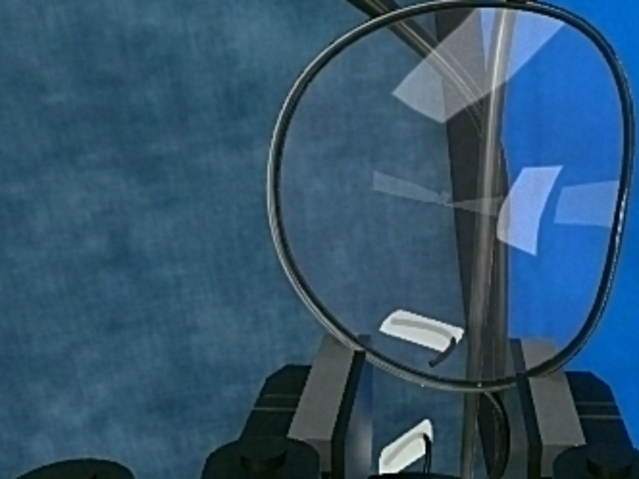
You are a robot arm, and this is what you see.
more remote of the surface at [35, 295] and the eyeglasses at pixel [397, 199] ... the surface at [35, 295]
more remote of the surface at [268, 337] and the surface at [618, 191] ... the surface at [268, 337]
the surface at [35, 295] distance from the eyeglasses at pixel [397, 199] ... 4.6 in
